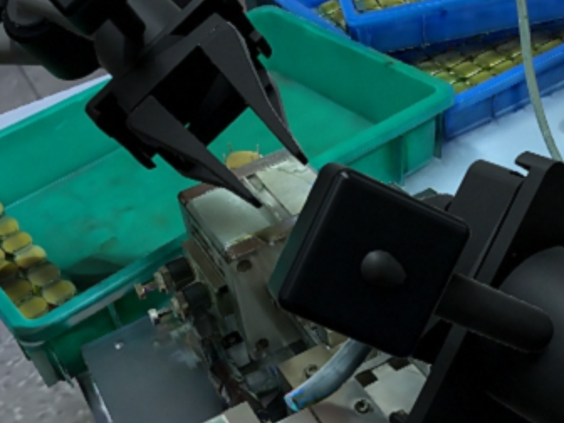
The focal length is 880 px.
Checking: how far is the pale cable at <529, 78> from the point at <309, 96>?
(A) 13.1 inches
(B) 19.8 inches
A
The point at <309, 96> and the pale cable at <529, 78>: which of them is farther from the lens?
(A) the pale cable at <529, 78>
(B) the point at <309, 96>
B
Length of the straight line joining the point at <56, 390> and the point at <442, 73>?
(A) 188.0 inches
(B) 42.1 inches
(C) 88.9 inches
B
